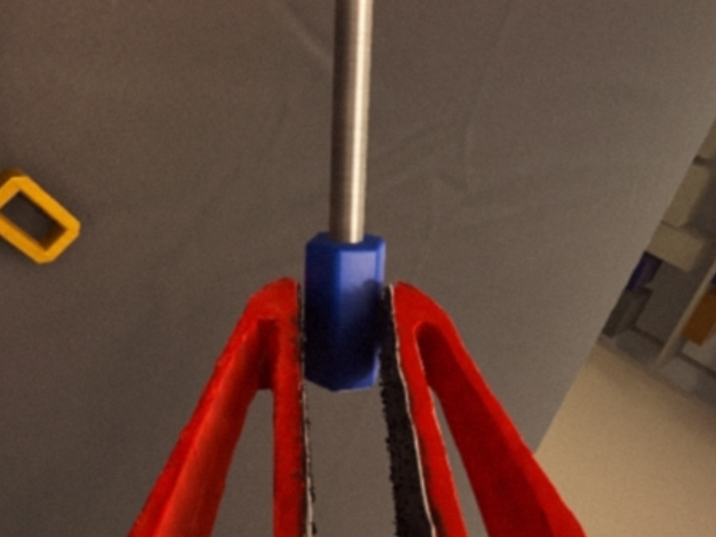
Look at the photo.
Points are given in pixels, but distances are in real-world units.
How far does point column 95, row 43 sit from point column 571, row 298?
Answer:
0.535m
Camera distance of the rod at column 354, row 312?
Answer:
0.096m
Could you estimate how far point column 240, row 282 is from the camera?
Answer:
0.281m
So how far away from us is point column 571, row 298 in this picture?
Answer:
0.637m
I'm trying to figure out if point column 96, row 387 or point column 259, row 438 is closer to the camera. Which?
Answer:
Point column 96, row 387
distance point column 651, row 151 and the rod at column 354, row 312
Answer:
0.560m
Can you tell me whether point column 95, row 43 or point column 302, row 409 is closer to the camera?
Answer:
Point column 302, row 409
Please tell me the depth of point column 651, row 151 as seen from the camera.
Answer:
0.587m
